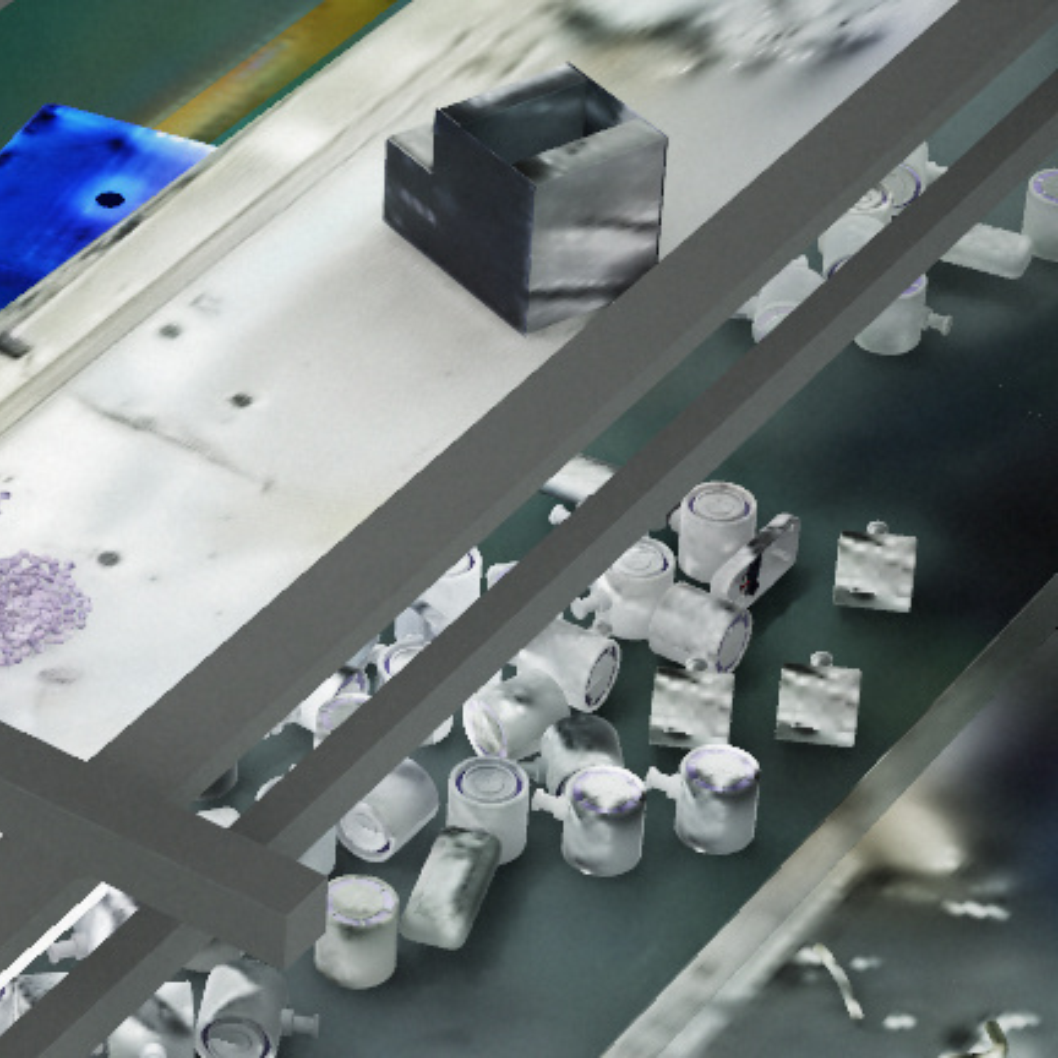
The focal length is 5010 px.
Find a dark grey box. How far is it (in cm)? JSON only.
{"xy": [576, 182], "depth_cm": 370.8}
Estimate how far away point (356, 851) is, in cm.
332.6
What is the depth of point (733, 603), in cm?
346.5
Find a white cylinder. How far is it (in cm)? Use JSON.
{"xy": [483, 829], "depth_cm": 329.8}
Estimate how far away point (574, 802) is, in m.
3.291
